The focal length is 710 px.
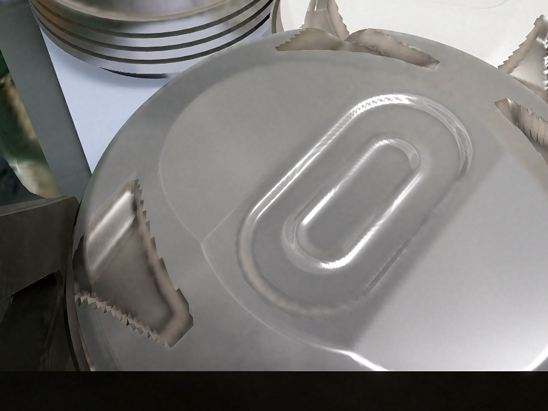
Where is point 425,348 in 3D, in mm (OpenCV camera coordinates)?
(17, 16, 81)

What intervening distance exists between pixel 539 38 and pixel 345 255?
0.11 m

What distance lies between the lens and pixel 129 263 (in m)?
0.09

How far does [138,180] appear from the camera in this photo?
0.314ft

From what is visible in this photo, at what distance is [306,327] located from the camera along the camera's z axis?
0.266 feet

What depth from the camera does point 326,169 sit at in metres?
0.09

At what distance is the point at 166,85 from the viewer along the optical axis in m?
0.11

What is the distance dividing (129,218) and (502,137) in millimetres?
51

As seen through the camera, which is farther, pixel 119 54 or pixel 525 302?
pixel 119 54

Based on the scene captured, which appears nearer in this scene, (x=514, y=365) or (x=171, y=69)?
(x=514, y=365)

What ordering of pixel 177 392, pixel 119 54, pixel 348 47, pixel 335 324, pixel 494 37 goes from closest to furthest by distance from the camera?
pixel 177 392
pixel 335 324
pixel 348 47
pixel 494 37
pixel 119 54

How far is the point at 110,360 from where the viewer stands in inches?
3.39

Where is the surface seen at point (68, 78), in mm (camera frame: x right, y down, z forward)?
(-63, -39, 217)

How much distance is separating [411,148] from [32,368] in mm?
58

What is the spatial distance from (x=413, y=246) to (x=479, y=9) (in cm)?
10.3

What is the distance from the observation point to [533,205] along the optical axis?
9.1 cm

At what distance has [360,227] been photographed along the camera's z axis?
0.291 ft

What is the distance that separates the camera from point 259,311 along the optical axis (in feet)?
0.27

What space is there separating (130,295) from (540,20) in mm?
129

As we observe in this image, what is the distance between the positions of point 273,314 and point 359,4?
0.360ft

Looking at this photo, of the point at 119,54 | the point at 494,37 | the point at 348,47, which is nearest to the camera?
the point at 348,47

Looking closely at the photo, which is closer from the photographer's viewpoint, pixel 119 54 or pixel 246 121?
pixel 246 121

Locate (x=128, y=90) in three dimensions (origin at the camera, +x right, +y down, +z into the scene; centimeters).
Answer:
(-4.4, -3.5, 21.4)
